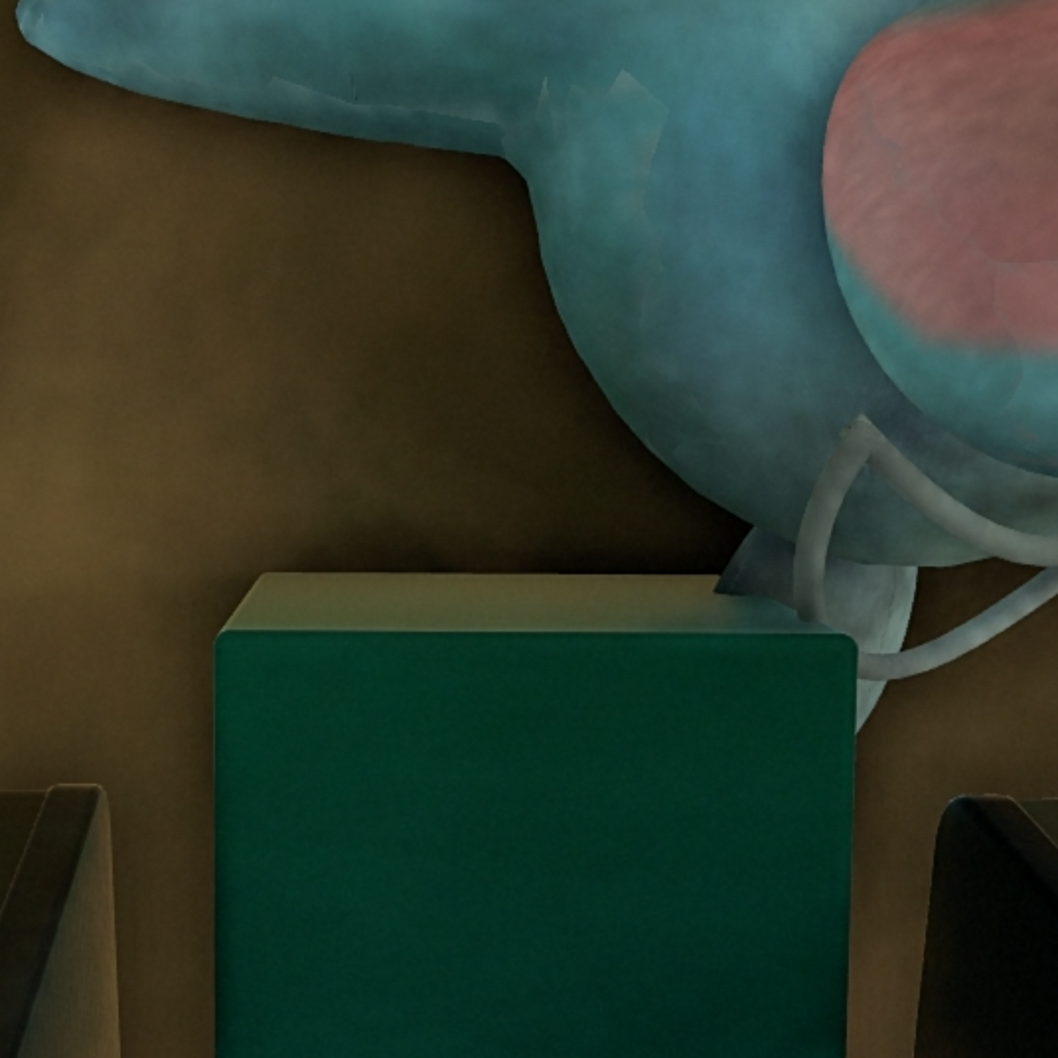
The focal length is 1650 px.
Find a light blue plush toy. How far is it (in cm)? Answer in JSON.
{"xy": [733, 60], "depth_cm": 7.3}
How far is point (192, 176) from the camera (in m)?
0.104
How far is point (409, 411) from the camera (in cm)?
10.5
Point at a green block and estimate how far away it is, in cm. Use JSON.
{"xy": [618, 843], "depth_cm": 7.5}
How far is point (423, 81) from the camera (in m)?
0.082
